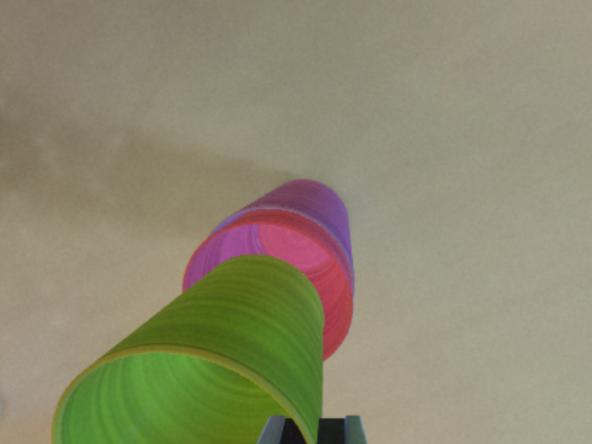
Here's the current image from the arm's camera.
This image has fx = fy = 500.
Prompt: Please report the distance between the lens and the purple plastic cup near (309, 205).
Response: Approximately 244 mm

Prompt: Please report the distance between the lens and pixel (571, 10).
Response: Approximately 245 mm

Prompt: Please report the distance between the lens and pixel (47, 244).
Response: Approximately 366 mm

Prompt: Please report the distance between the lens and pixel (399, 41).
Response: Approximately 269 mm

